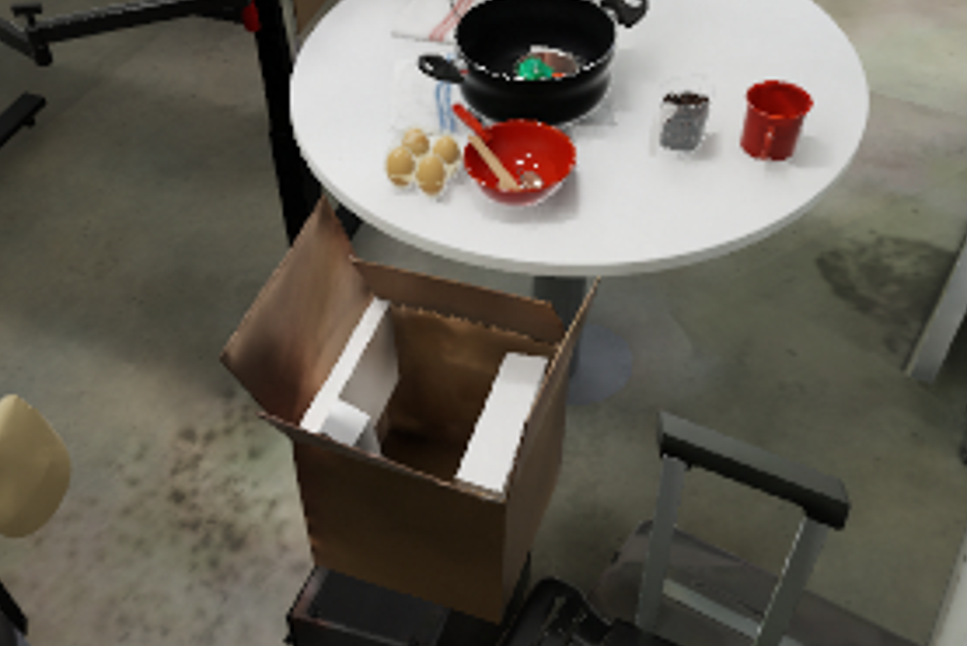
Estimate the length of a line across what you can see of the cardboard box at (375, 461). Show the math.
Real size ≈ 40.1 cm
Edge pixels: (343, 572), (430, 275)
Size in pixels = √((430 − 343)² + (572 − 275)²) = 309 px
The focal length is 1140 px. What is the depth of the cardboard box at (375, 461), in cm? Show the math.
Distance from the camera = focal length × real size / size in pixels = 1140 × 40.1 / 309 = 147.9 cm
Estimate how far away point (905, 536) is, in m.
2.062
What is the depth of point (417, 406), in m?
1.584
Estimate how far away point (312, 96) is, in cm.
181.6
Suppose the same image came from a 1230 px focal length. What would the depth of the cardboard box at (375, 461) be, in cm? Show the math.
Distance from the camera = focal length × real size / size in pixels = 1230 × 40.1 / 309 = 159.6 cm
